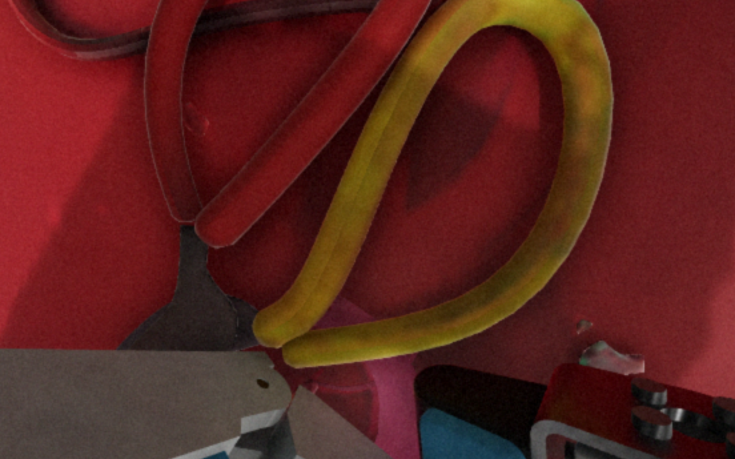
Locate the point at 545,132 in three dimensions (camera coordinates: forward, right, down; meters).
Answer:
(0.072, 0.042, -0.023)

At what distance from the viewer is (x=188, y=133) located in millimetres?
72

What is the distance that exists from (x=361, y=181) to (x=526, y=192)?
0.042m

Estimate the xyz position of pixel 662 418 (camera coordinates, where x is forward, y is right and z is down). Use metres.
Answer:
(0.040, 0.039, 0.025)

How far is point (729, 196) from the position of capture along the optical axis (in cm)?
7.4

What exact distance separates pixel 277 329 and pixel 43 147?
0.082m

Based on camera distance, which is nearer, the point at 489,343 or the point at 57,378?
the point at 57,378

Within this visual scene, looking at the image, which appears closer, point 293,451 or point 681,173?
point 293,451

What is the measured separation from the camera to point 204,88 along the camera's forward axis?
71mm

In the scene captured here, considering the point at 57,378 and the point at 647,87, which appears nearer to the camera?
the point at 57,378

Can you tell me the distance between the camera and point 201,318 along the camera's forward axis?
6.5cm

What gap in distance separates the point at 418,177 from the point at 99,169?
8.6 centimetres

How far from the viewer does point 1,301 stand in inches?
2.94

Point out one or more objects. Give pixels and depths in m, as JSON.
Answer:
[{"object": "scissors", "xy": [402, 93], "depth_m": 0.061}, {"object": "black cable", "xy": [221, 20], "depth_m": 0.066}]

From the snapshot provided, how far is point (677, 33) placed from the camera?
2.80 inches

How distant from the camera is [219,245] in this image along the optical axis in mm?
63

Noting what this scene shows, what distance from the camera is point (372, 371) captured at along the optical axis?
73mm

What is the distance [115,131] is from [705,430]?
13.2 cm
